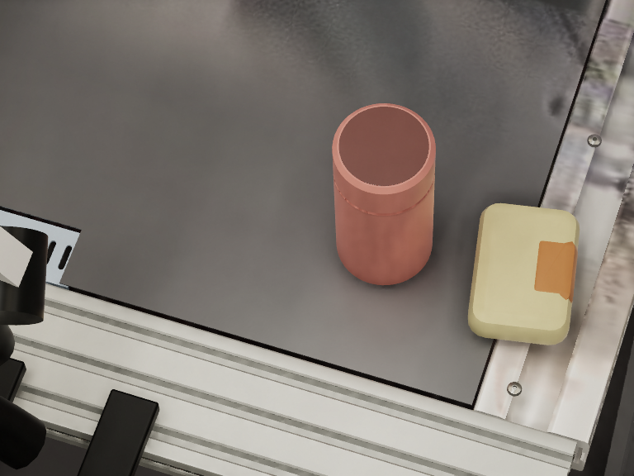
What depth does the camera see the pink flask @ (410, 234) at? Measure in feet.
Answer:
5.0 feet
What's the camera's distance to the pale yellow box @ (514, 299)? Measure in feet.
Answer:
5.0 feet
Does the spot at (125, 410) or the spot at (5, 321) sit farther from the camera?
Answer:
The spot at (125, 410)
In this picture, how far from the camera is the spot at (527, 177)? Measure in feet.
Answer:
5.3 feet
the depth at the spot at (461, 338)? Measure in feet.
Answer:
5.1 feet
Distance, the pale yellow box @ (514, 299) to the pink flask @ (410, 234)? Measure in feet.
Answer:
0.3 feet
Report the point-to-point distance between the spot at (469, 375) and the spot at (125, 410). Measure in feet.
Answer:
0.7 feet
